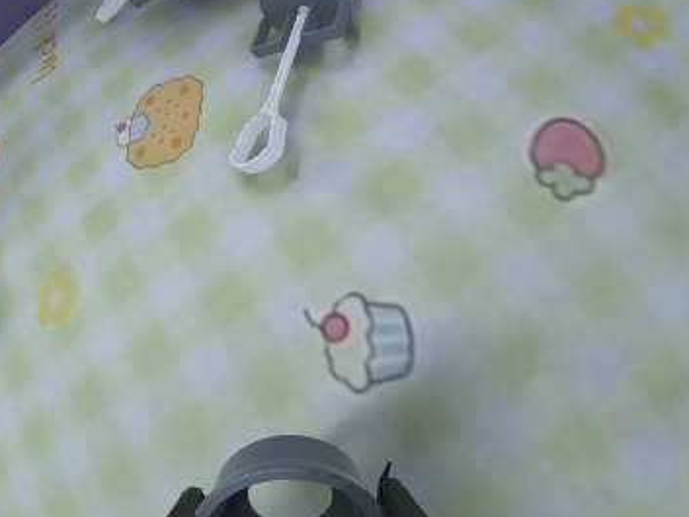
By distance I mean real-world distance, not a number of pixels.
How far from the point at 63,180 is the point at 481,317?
0.867 feet

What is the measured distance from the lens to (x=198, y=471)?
0.21m

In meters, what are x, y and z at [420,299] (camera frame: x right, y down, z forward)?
(0.032, 0.017, 0.212)

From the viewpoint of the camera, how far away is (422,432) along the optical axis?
0.19 meters

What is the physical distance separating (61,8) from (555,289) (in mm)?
456

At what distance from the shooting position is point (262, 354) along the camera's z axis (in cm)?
22.0

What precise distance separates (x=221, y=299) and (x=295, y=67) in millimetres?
136

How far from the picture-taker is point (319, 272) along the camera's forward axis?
0.23 m

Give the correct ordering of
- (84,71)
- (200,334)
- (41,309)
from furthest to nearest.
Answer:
1. (84,71)
2. (41,309)
3. (200,334)

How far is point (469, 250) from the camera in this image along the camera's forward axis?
213 millimetres

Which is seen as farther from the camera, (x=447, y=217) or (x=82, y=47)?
(x=82, y=47)

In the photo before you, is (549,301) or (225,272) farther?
(225,272)

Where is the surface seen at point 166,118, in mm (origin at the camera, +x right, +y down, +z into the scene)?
(-105, -85, 285)

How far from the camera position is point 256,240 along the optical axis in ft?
0.79

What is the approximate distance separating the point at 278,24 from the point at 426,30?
0.271ft

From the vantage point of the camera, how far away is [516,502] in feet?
0.57

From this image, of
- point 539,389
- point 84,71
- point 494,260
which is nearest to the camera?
point 539,389

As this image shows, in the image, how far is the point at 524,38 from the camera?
243 millimetres

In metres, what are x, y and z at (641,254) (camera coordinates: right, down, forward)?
(0.127, -0.003, 0.194)

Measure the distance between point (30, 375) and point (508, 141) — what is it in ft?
0.94

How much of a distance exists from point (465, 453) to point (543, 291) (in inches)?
2.84

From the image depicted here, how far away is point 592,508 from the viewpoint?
0.544ft

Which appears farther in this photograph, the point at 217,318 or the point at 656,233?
the point at 217,318
